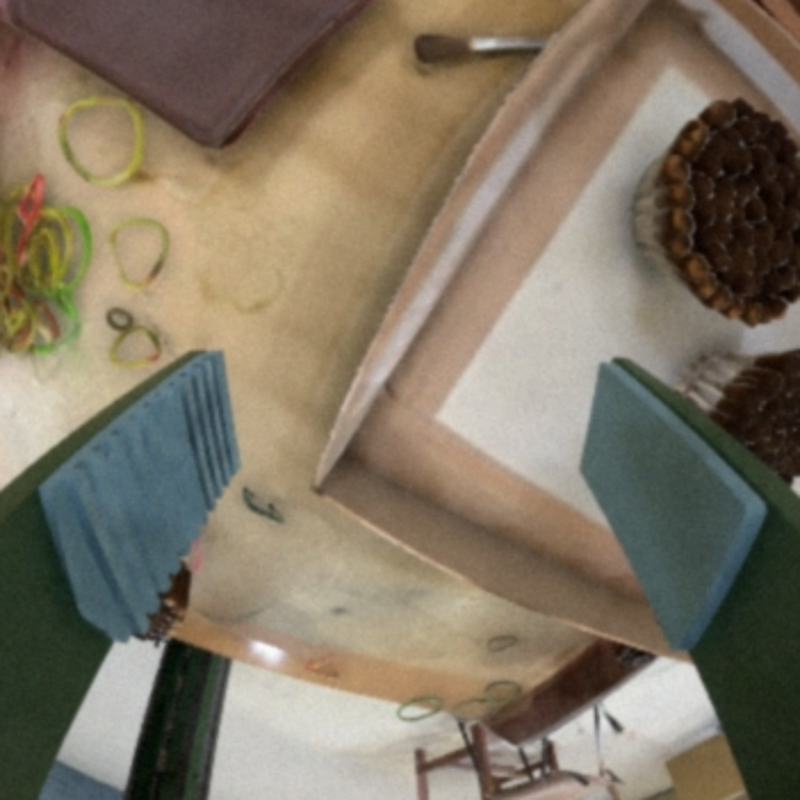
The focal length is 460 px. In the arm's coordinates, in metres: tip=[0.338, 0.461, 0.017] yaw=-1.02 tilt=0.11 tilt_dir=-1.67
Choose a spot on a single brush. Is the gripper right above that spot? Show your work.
Single brush: pixel (450, 46)
Where the gripper would land: (392, 312)
Error right in the image ≈ 0.020 m
Error up in the image ≈ 0.094 m
Image right, in the arm's axes = (cos(yaw), sin(yaw)) = (cos(-1.02), sin(-1.02)) = (0.523, -0.852)
Image up, in the arm's axes = (-sin(yaw), cos(yaw)) = (0.852, 0.523)
Move = error right · image right + error up · image up = 0.020 · (0.523, -0.852) + 0.094 · (0.852, 0.523) = (0.091, 0.032) m
New position = tip + move = (0.338, 0.461) + (0.091, 0.032) = (0.429, 0.493) m
Distance to move = √(0.091² + 0.032²) = 0.096 m
Lined up (within 0.02 m)? 0.096 ≥ 0.02, so no
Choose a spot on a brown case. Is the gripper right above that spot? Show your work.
Brown case: pixel (210, 26)
Where the gripper would land: (392, 312)
Error right in the image ≈ -0.058 m
Error up in the image ≈ 0.104 m
Image right, in the arm's axes = (cos(yaw), sin(yaw)) = (cos(-1.02), sin(-1.02)) = (0.523, -0.852)
Image up, in the arm's axes = (-sin(yaw), cos(yaw)) = (0.852, 0.523)
Move = error right · image right + error up · image up = -0.058 · (0.523, -0.852) + 0.104 · (0.852, 0.523) = (0.058, 0.104) m
New position = tip + move = (0.338, 0.461) + (0.058, 0.104) = (0.396, 0.565) m
Distance to move = √(0.058² + 0.104²) = 0.119 m
Lined up (within 0.02 m)? 0.119 ≥ 0.02, so no
